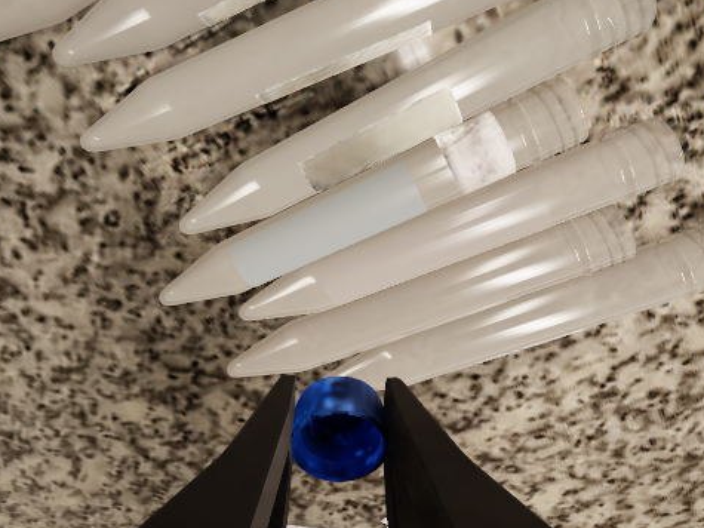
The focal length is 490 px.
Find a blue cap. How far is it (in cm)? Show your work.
Pixel: (323, 411)
Opposite edges: (339, 375), (339, 482)
Span in the image = 482 - 375 = 107 px
Real span ~ 2.2 cm
Depth = focal length * real span / span in the image = 490 * 2.2 / 107 = 10.1 cm
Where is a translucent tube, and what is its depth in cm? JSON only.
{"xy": [21, 5], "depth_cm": 10.0}
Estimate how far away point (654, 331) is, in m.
0.153
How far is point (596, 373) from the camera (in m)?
0.160
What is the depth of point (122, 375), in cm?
16.2
